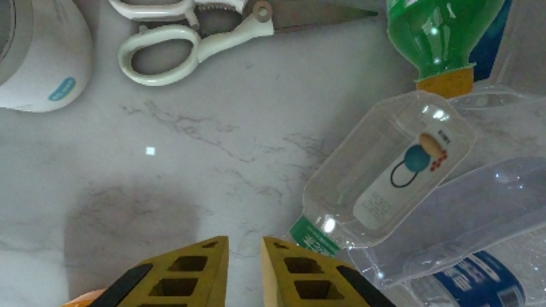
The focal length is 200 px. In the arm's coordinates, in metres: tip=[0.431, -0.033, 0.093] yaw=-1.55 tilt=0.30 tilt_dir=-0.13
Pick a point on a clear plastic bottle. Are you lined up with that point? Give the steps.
Clear plastic bottle: pixel (343, 188)
Spot straight below the gripper: (241, 195)
Error right in the image ≈ 0.065 m
Error up in the image ≈ 0.020 m
Image right, in the arm's axes = (cos(yaw), sin(yaw)) = (cos(-1.55), sin(-1.55)) = (0.021, -1.000)
Image up, in the arm's axes = (-sin(yaw), cos(yaw)) = (1.000, 0.021)
Move = error right · image right + error up · image up = 0.065 · (0.021, -1.000) + 0.020 · (1.000, 0.021) = (0.021, -0.065) m
Target = tip + move = (0.431, -0.033) + (0.021, -0.065) = (0.452, -0.098) m
Distance to move = √(0.021² + (-0.065)²) = 0.068 m
Lined up (within 0.02 m)? 0.068 ≥ 0.02, so no
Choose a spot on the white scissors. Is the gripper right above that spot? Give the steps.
White scissors: pixel (264, 22)
Spot straight below the gripper: (241, 195)
Error right in the image ≈ 0.015 m
Error up in the image ≈ 0.138 m
Image right, in the arm's axes = (cos(yaw), sin(yaw)) = (cos(-1.55), sin(-1.55)) = (0.021, -1.000)
Image up, in the arm's axes = (-sin(yaw), cos(yaw)) = (1.000, 0.021)
Move = error right · image right + error up · image up = 0.015 · (0.021, -1.000) + 0.138 · (1.000, 0.021) = (0.138, -0.012) m
Target = tip + move = (0.431, -0.033) + (0.138, -0.012) = (0.569, -0.045) m
Distance to move = √(0.138² + (-0.012)²) = 0.139 m
Lined up (within 0.02 m)? 0.139 ≥ 0.02, so no
